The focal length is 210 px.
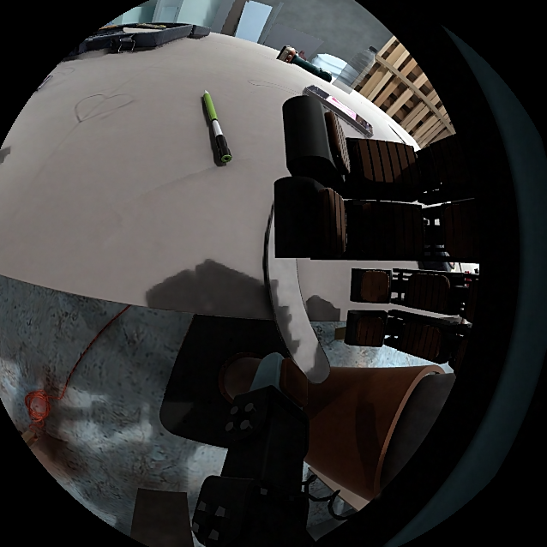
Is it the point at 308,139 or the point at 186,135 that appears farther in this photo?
the point at 186,135

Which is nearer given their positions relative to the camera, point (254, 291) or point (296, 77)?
point (254, 291)

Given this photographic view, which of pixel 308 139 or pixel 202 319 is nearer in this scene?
pixel 308 139

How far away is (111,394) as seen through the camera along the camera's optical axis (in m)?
0.582

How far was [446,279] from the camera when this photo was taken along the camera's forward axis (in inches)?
2.90

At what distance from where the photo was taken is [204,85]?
0.595ft

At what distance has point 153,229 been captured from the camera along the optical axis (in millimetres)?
107

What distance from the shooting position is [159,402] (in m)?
0.670

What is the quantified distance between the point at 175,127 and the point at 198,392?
0.653 m

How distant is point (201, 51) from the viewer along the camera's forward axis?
0.237 meters

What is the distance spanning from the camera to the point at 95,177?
0.317ft

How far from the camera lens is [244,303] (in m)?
0.116

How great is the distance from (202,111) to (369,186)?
20.1 cm

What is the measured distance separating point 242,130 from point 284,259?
0.466 ft

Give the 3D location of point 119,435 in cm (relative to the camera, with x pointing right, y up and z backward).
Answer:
(-67.2, -70.5, -52.3)

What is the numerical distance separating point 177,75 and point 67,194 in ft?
0.784

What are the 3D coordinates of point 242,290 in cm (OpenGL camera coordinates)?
(-1.8, -1.0, -11.8)
